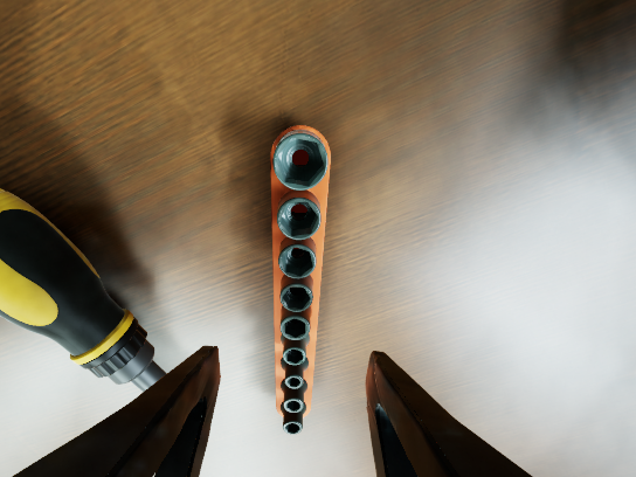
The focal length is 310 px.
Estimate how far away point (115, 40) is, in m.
0.09
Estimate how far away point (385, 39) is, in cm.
9.3
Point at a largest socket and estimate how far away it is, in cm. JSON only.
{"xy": [308, 171], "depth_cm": 9.7}
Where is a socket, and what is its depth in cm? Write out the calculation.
Pixel: (289, 221)
Edge pixels: (277, 214), (321, 214)
Span in the image = 321 - 277 = 44 px
Real span ≈ 1.3 cm
Depth = focal length * real span / span in the image = 310 * 1.3 / 44 = 9.2 cm
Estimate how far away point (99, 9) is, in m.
0.09
